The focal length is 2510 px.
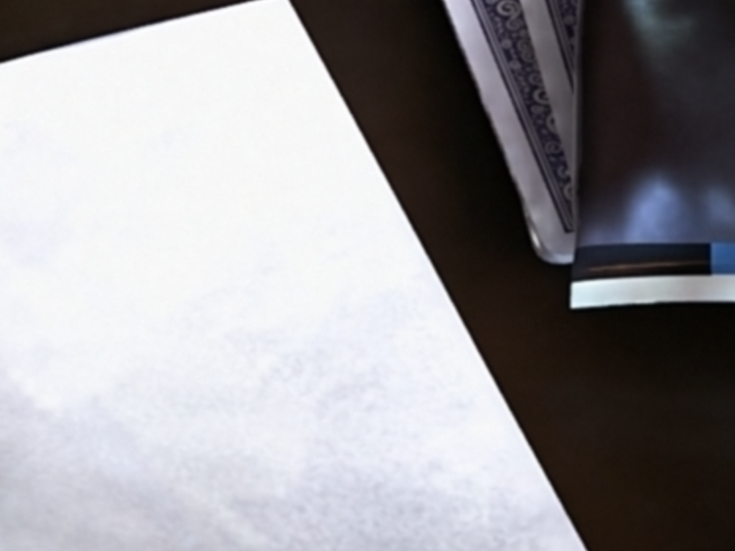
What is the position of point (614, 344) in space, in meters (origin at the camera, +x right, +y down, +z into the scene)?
(0.040, 0.011, 0.415)

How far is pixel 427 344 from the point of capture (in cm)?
41.2

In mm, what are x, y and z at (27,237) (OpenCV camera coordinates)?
(-57, -6, 421)

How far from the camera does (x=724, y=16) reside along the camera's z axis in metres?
0.422

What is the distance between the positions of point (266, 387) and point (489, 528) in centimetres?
4.4

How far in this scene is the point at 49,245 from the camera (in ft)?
1.380

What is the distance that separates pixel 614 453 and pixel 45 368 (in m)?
0.092

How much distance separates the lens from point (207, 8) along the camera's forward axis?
0.457 m

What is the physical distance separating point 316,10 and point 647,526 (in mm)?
119

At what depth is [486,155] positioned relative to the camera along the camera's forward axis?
437mm

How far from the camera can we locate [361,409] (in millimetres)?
405

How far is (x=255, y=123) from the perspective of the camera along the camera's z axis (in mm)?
439

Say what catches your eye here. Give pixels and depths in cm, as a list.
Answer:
- granola bar [721,128]: 41.0 cm

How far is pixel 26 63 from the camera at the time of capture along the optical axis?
444 millimetres
